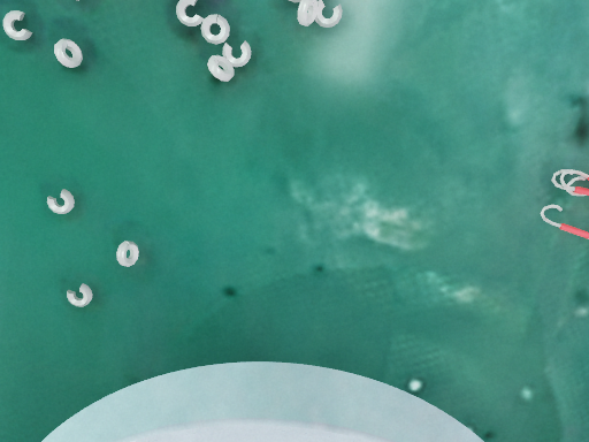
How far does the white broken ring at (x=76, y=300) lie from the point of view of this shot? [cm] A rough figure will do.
Around 14 cm.
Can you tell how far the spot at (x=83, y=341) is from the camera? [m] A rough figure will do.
Around 0.14 m.
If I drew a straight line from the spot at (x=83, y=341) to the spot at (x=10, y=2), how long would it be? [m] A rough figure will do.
Around 0.08 m.
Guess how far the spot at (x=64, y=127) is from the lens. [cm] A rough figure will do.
Around 13 cm.
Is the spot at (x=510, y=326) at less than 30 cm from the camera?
Yes.
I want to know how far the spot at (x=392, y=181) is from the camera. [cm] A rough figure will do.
Around 13 cm.
